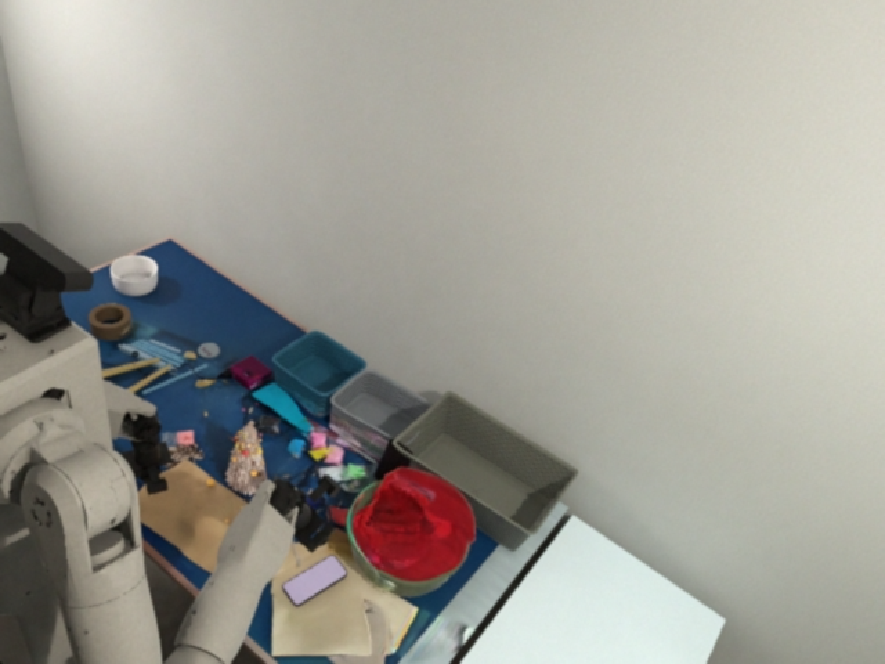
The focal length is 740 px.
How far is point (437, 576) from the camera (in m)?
1.701
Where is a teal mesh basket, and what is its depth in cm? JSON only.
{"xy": [304, 376], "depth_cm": 224.3}
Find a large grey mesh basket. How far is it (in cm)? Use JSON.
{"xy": [469, 446], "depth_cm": 212.2}
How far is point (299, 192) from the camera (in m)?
2.188
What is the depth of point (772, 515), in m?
1.714
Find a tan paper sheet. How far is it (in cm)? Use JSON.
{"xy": [342, 631], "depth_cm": 166.4}
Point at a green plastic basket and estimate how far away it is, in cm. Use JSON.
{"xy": [401, 515], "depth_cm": 180.2}
